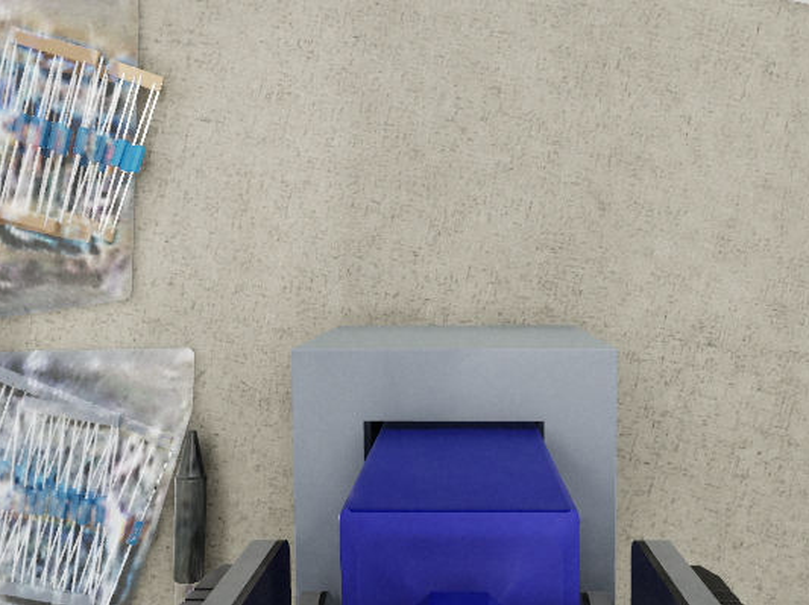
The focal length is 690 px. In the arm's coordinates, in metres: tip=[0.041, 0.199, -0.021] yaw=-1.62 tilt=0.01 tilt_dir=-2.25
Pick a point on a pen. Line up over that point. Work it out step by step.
Pen: pixel (195, 526)
Spot straight below the gripper: (458, 488)
Gap right in the image ≈ -0.099 m
Gap up in the image ≈ -0.031 m
Image right, in the arm's axes = (cos(yaw), sin(yaw)) = (cos(-1.62), sin(-1.62)) = (-0.049, -0.999)
Image up, in the arm's axes = (-sin(yaw), cos(yaw)) = (0.999, -0.049)
Move = gap right × image right + gap up × image up = -0.099 × (-0.049, -0.999) + (-0.031) × (0.999, -0.049) = (-0.026, 0.100) m
New position = tip + move = (0.041, 0.199) + (-0.026, 0.100) = (0.015, 0.299) m
Distance to move = √((-0.026)² + 0.100²) = 0.103 m
Lined up before moving (within 0.02 m)? 0.103 ≥ 0.02, so no
